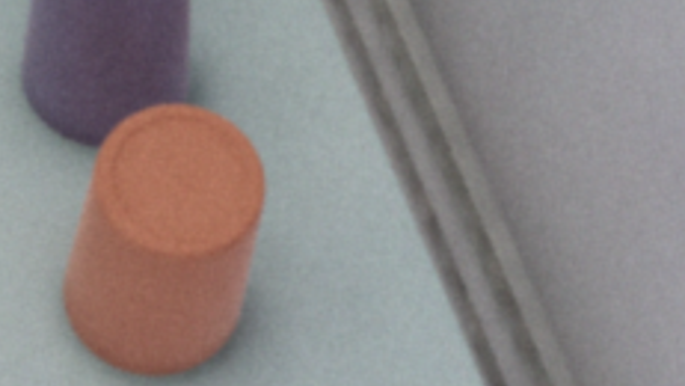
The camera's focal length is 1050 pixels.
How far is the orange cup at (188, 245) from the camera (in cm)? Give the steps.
Actual size ~ 7.0 cm
Edge pixels: (80, 219), (251, 261)
Apparent size = sqrt((251 - 80)**2 + (261 - 219)**2) = 176 px
Depth = focal length * actual size / apparent size = 1050 * 7.0 / 176 = 41.8 cm
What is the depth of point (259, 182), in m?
0.405
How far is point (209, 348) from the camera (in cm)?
49.3
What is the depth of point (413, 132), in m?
0.599
